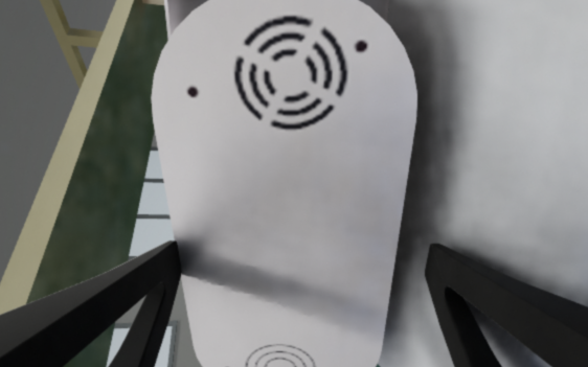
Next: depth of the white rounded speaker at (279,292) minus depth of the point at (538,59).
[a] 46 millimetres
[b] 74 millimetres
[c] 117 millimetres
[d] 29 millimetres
[a] 46 millimetres

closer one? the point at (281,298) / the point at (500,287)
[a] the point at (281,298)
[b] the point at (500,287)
[b] the point at (500,287)

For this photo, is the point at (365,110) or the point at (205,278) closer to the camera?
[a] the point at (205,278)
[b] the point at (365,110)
[b] the point at (365,110)

